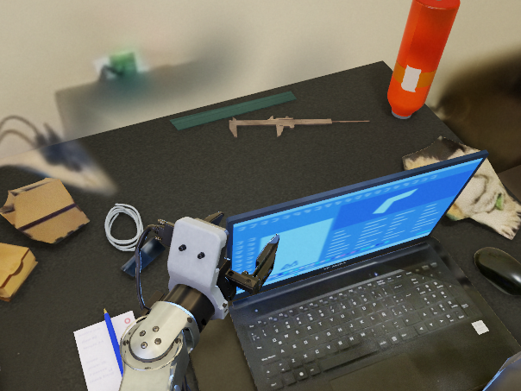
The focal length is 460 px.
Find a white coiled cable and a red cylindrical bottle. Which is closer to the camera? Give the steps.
White coiled cable: pixel (109, 238), depth ~ 77.1 cm
Red cylindrical bottle: pixel (417, 78), depth ~ 94.4 cm
Comparison: 77.1 < 94.4
Closer: white coiled cable
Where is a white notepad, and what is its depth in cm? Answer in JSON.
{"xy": [93, 361], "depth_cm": 65.2}
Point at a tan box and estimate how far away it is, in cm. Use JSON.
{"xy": [28, 209], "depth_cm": 76.8}
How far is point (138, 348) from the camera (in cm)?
40.2
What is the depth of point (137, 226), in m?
0.79
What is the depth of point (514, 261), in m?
0.76
